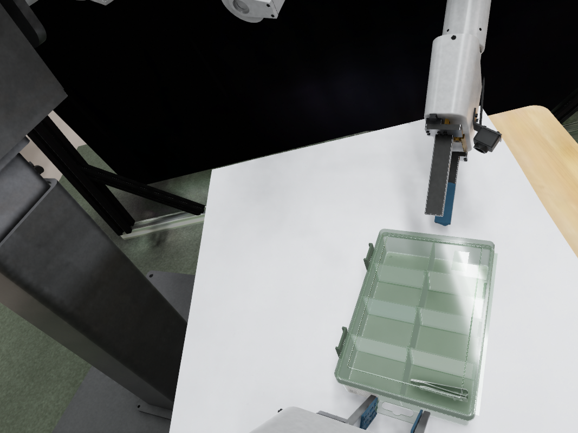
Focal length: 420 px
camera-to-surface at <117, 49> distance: 1.51 m.
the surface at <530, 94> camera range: 1.59 m.
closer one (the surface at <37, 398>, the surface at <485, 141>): The surface at <485, 141>.
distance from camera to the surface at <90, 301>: 0.65 m.
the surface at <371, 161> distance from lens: 0.70 m.
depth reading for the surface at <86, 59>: 1.53 m.
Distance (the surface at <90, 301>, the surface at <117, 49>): 1.17 m.
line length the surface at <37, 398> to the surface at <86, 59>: 1.19 m.
